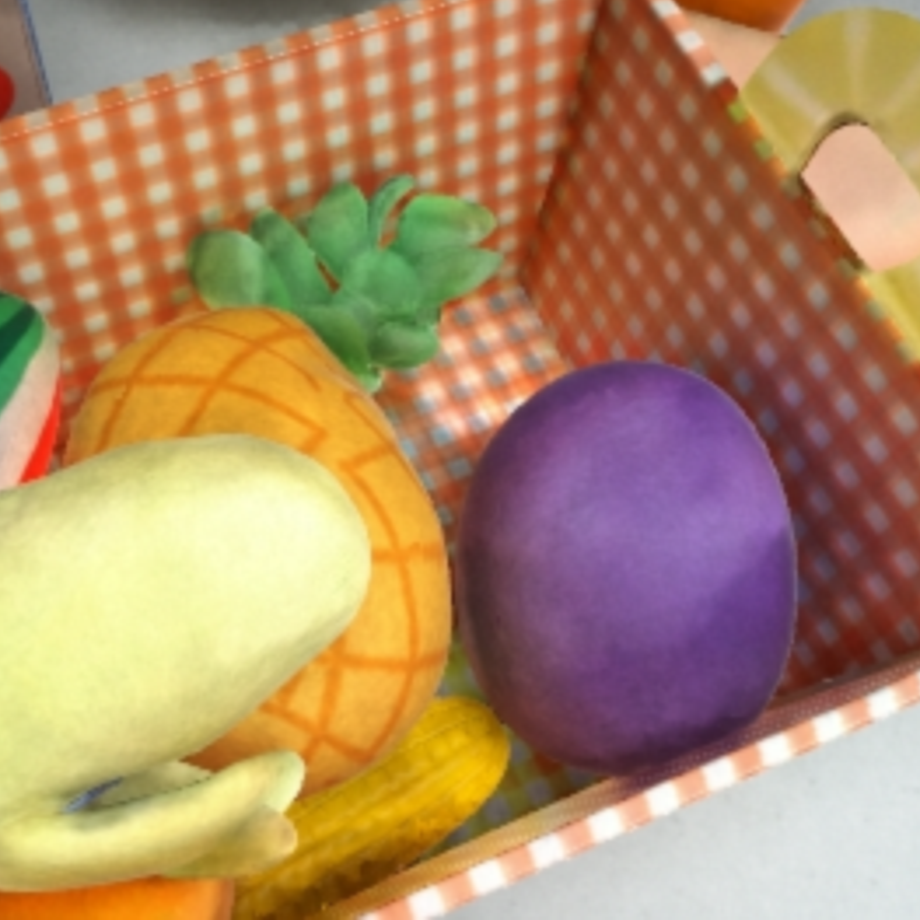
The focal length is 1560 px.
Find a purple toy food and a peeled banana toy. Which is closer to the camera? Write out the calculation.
Purple toy food: pixel (634, 641), depth ≈ 30.0 cm
Peeled banana toy: pixel (134, 585), depth ≈ 22.8 cm
Comparison: 22.8 < 30.0
Closer to the camera: peeled banana toy
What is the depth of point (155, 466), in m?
0.24
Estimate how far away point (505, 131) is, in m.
0.38
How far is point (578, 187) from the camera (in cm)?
38.5
